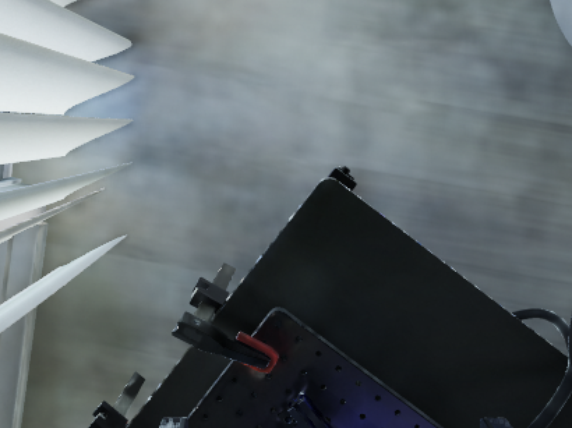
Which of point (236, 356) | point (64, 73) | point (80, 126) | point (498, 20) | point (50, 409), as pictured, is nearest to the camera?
point (236, 356)

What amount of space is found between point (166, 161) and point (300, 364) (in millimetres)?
863

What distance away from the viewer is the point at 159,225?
136.3 cm

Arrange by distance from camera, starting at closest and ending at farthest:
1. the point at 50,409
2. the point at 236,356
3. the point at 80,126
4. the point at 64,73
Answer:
1. the point at 236,356
2. the point at 64,73
3. the point at 80,126
4. the point at 50,409

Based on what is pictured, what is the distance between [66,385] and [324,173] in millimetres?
841

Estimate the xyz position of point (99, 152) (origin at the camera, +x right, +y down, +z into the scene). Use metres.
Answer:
(-0.445, -0.147, 1.342)

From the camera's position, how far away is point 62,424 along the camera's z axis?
1451 millimetres

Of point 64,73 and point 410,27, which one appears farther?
point 410,27

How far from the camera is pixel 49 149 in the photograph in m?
1.190

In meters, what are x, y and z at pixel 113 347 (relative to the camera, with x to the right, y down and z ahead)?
(-0.430, 0.334, 1.415)

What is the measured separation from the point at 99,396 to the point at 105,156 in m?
0.607

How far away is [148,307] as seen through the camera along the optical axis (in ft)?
4.578

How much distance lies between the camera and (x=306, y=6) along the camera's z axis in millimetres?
1273

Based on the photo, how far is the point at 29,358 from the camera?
142.4cm

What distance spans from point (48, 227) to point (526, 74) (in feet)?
3.877

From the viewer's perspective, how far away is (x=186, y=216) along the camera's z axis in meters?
1.357

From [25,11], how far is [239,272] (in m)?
0.748

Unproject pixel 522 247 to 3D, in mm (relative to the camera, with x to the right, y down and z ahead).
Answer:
(555, 78, 1337)

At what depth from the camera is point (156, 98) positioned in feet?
4.322

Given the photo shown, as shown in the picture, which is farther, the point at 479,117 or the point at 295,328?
the point at 479,117

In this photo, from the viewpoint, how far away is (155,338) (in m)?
1.407

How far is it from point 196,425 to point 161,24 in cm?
97.9

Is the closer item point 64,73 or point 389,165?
point 64,73
